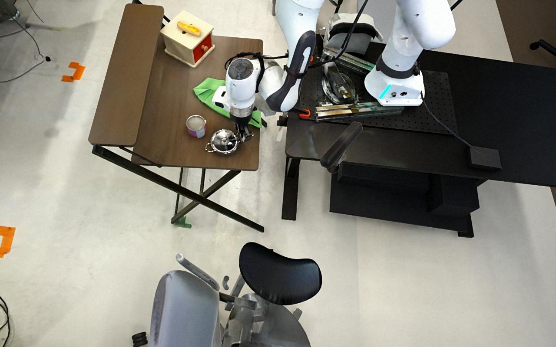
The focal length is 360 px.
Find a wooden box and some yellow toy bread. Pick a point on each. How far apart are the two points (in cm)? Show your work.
Wooden box: pixel (181, 41), depth ≈ 134.9 cm
Yellow toy bread: pixel (188, 27), depth ≈ 135.5 cm
Gap across the image ≈ 6.4 cm
Depth gap = 135.5 − 134.9 = 0.6 cm
Total distance = √(gap across the image² + depth gap²) = √(6.4² + 0.6²) = 6.4 cm
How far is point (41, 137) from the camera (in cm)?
200.5
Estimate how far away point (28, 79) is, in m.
2.159
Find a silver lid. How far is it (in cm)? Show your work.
Position in the image: (227, 137)
Opposite edges: (210, 141), (238, 141)
Span in pixels = 238 − 210 = 28 px
True span ≈ 9.8 cm
Depth = focal length × true span ÷ span in pixels = 360 × 9.8 ÷ 28 = 126.0 cm
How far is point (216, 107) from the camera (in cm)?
136.0
